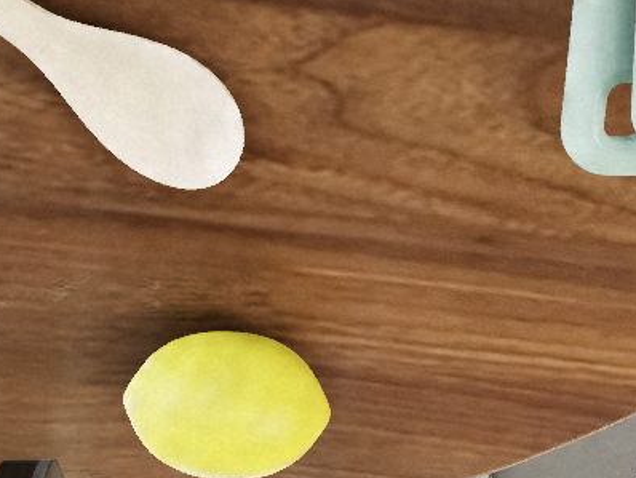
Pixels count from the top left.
Operator: how much do we shift the wrist sideways to center the fingers on the wooden spoon near 200,127
Answer in inches. A rough figure will do. Answer in JSON. Positive means left.
Robot: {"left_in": 2}
Operator: how much do we shift the wrist sideways to center the fingers on the yellow lemon near 280,403
Answer in inches. A rough figure will do. Answer in JSON. Positive means left.
Robot: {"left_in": 1}
Operator: how much do we shift the wrist sideways to center the fingers on the point at 13,64
Answer in inches. A rough figure will do. Answer in JSON. Use signs: + is left.
Robot: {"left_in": 4}
Operator: how much do we shift the wrist sideways to center the fingers on the point at 55,250
Answer in inches. A rough figure will do. Answer in JSON. Use signs: + is left.
Robot: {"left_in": 4}
Operator: How far forward along the gripper's pointing direction does the wooden spoon near 200,127 sit relative to the gripper's fingertips, in inches? A rough figure will do. Answer in JSON.
Robot: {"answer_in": 5}
Operator: Moving forward 2 inches along where it's aimed, does the hand stay short of the point at 13,64? Answer in JSON.
Robot: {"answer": true}
